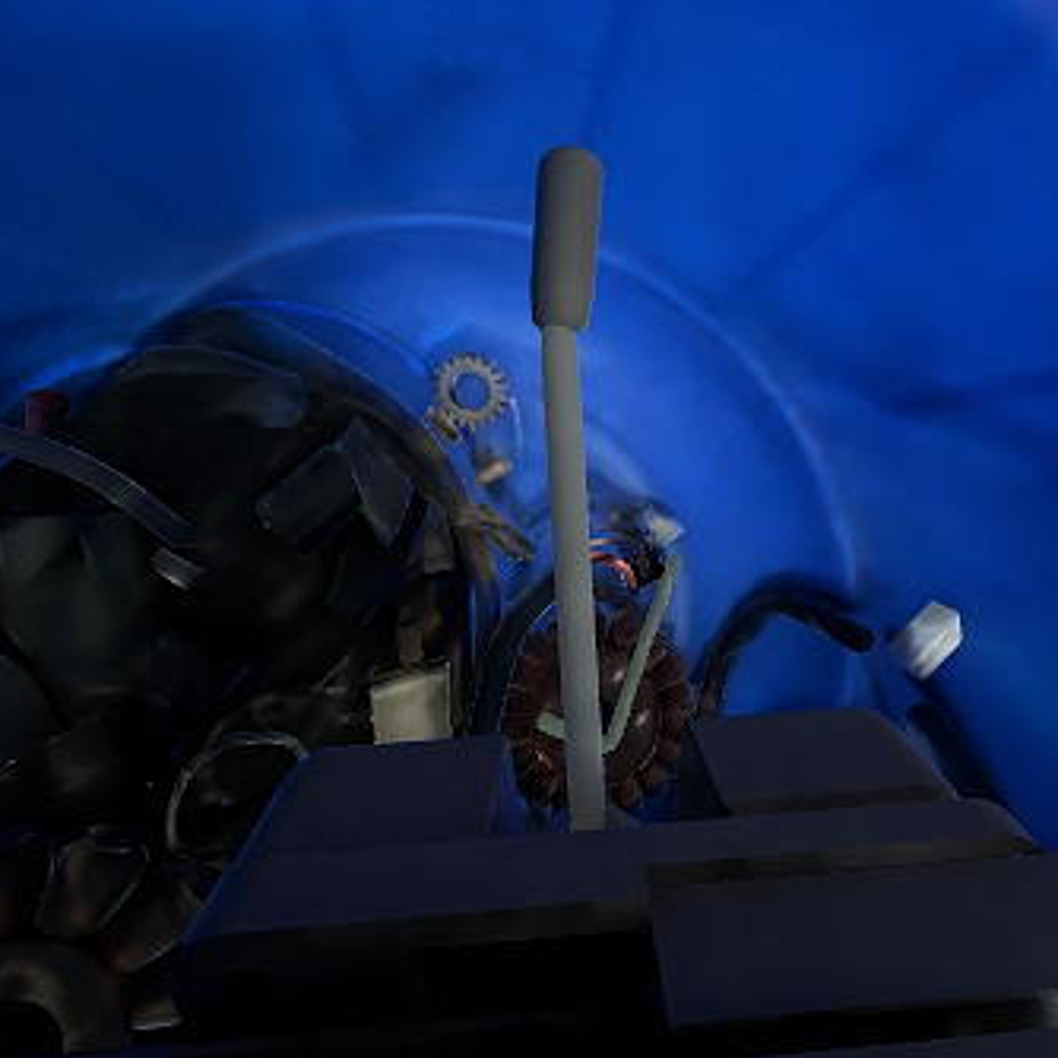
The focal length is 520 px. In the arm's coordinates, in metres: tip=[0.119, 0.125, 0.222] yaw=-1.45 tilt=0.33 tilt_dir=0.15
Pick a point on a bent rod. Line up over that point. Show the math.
Bent rod: pixel (619, 720)
Going straight down, the gripper lands at: (575, 669)
Gap right in the image: about 0.020 m
Gap up in the image: about -0.025 m
Image right, in the arm's axes = (cos(yaw), sin(yaw)) = (cos(-1.45), sin(-1.45)) = (0.121, -0.993)
Image up, in the arm's axes = (-sin(yaw), cos(yaw)) = (0.993, 0.121)
Move = gap right * image right + gap up * image up = 0.020 * (0.121, -0.993) + (-0.025) * (0.993, 0.121) = (-0.022, -0.023) m
New position = tip + move = (0.119, 0.125) + (-0.022, -0.023) = (0.097, 0.102) m
Distance to move = sqrt((-0.022)^2 + (-0.023)^2) = 0.032 m
Lined up before the move (within 0.02 m)? 0.032 >= 0.02, so no
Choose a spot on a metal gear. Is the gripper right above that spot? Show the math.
Metal gear: pixel (451, 407)
Going straight down, the gripper lands at: (575, 669)
Gap right in the image: about -0.062 m
Gap up in the image: about 0.147 m
Image right, in the arm's axes = (cos(yaw), sin(yaw)) = (cos(-1.45), sin(-1.45)) = (0.121, -0.993)
Image up, in the arm's axes = (-sin(yaw), cos(yaw)) = (0.993, 0.121)
Move = gap right * image right + gap up * image up = -0.062 * (0.121, -0.993) + 0.147 * (0.993, 0.121) = (0.138, 0.079) m
New position = tip + move = (0.119, 0.125) + (0.138, 0.079) = (0.257, 0.204) m
Distance to move = sqrt(0.138^2 + 0.079^2) = 0.159 m
Lined up (within 0.02 m)? 0.159 >= 0.02, so no
